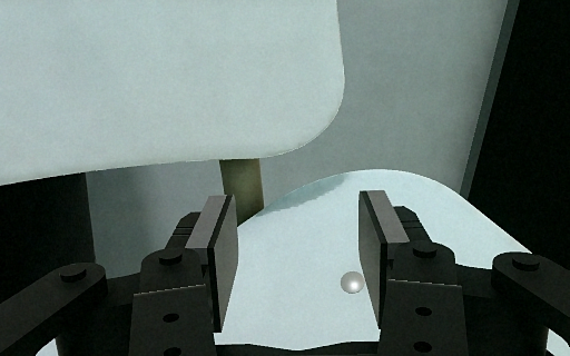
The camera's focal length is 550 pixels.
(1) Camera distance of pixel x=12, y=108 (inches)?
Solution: 8.4
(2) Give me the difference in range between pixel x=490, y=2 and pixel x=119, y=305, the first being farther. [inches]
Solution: 18.1
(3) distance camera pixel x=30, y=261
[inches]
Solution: 14.7
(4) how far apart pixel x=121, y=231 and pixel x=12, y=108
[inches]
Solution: 20.8
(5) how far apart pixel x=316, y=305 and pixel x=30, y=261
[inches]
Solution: 8.8
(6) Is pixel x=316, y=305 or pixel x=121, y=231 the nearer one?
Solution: pixel x=316, y=305
